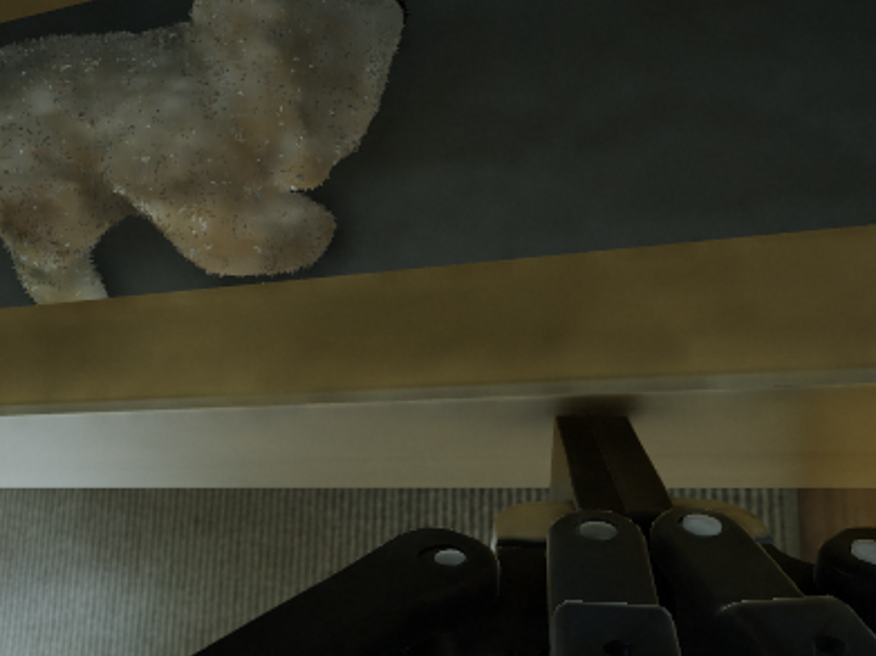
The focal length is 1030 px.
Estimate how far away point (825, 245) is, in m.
0.139
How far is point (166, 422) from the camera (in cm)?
18.8
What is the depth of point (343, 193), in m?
0.390
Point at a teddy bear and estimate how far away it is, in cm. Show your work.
Pixel: (252, 70)
Edges: (172, 25), (226, 275)
Span in pixels = sqrt((226 - 172)^2 + (275 - 25)^2) = 256 px
True span ≈ 8.8 cm
Depth = focal length * true span / span in pixels = 1030 * 8.8 / 256 = 35.4 cm
